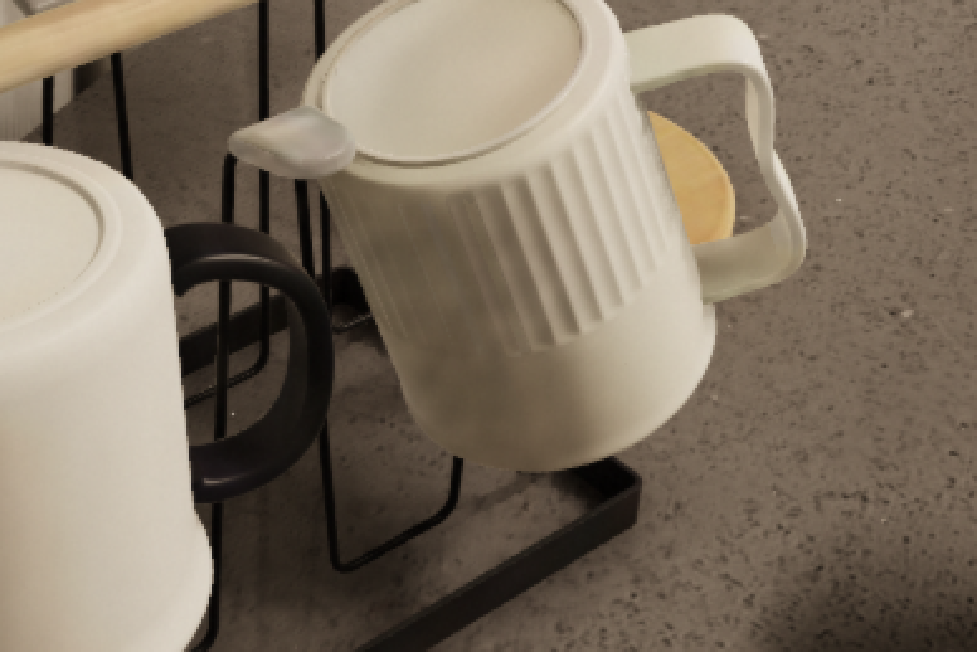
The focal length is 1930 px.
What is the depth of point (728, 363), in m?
0.594
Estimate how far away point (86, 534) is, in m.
0.359
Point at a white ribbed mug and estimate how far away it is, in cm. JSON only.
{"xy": [580, 310], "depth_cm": 43.3}
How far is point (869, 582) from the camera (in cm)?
51.6
